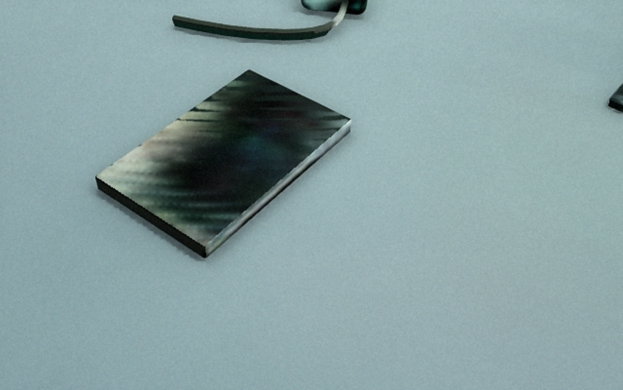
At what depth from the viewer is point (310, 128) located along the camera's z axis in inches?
20.35

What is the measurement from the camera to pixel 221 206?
0.46 meters

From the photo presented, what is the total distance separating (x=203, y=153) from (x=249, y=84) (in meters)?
0.08

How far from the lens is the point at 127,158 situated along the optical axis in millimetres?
490

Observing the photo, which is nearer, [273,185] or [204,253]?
[204,253]

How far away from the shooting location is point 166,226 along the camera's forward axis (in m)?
0.45

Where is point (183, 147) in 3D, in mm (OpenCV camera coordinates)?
(-89, -33, 499)

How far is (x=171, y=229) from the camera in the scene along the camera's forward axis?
45.0 cm

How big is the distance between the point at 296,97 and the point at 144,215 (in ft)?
0.50

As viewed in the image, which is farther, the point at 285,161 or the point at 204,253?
the point at 285,161

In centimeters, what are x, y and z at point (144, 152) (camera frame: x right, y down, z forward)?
(-11.5, -2.9, 49.4)

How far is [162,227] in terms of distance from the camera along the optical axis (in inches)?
18.00

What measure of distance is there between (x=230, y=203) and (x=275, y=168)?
4.4 centimetres

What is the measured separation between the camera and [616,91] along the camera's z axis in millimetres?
568

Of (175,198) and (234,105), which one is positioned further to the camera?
(234,105)

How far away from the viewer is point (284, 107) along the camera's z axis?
533 millimetres

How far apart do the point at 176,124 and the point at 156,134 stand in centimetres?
1.7
